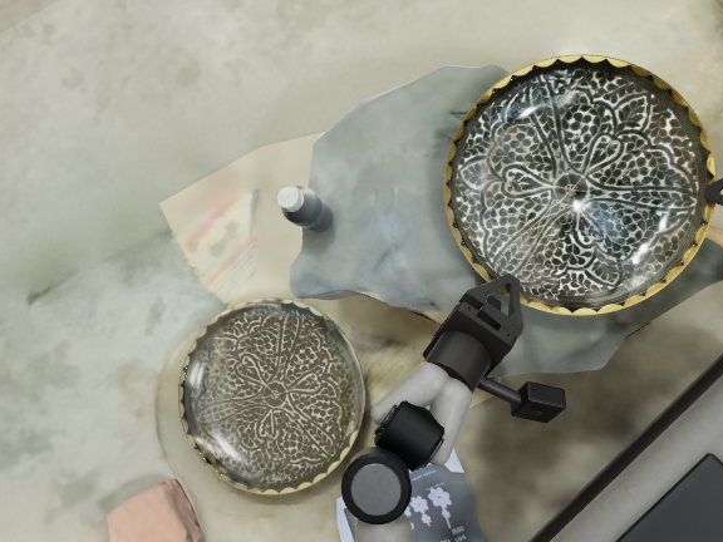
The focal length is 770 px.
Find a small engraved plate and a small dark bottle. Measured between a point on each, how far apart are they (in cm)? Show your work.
Small engraved plate: at (246, 378), depth ~ 115.9 cm
Small dark bottle: at (318, 221), depth ~ 90.7 cm
Gap in the image plane ~ 24.4 cm
Depth gap = 115.9 - 90.7 = 25.2 cm
Distance = sqrt(gap in the image plane**2 + depth gap**2) = sqrt(24.4**2 + 25.2**2) = 35.1 cm
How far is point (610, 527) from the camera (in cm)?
83.7
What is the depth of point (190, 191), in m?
1.248
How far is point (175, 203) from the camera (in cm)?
125.1
